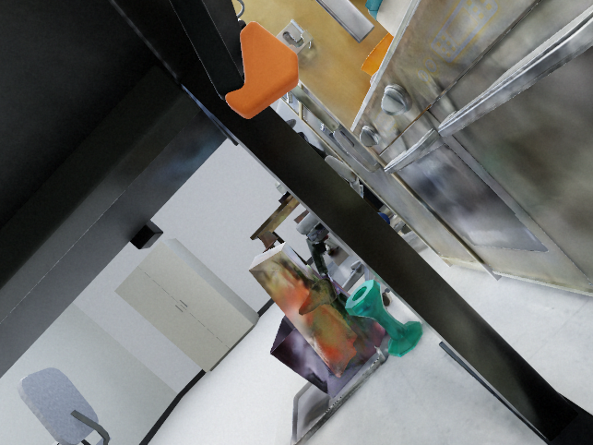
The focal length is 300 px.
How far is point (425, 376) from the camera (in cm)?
75.5
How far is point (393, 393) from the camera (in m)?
0.802
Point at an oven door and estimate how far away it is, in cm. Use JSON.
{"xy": [499, 234], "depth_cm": 62.5}
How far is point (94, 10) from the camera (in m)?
0.270
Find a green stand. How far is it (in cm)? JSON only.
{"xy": [407, 333], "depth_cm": 91.9}
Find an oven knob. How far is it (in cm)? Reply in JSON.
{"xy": [394, 106], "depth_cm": 49.7}
